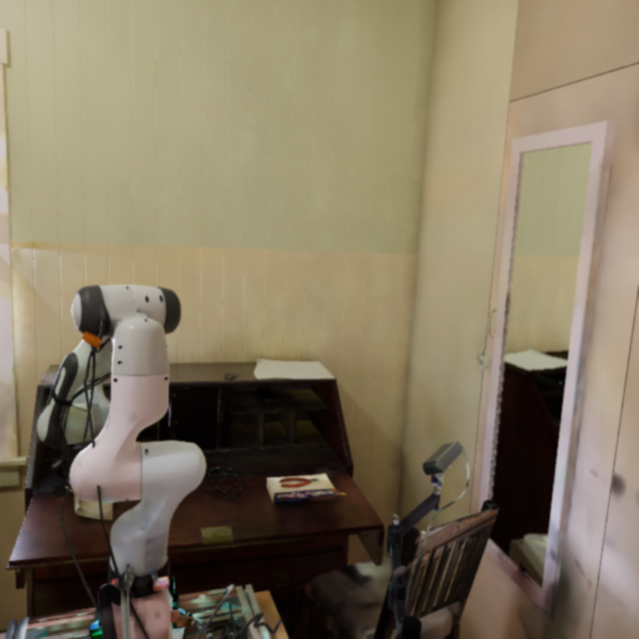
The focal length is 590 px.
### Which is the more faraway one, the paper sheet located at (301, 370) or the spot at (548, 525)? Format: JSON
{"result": "paper sheet located at (301, 370)"}

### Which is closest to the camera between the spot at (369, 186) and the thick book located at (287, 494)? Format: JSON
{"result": "thick book located at (287, 494)"}

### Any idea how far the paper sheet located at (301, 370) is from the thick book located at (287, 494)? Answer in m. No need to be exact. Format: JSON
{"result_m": 0.6}

